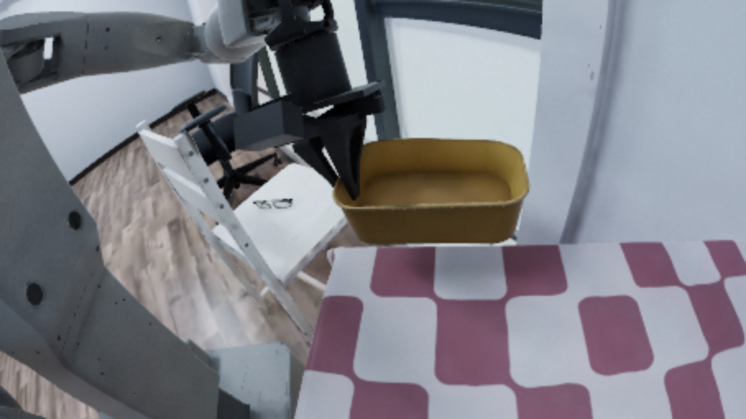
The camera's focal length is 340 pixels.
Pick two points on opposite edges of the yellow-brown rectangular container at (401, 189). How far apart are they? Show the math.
Real span ≈ 17.2 cm
Opposite edges: (331, 191), (528, 191)
Span in the image = 528 − 331 = 197 px
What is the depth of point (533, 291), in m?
0.320
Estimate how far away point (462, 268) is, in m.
0.349
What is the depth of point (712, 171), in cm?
36.3
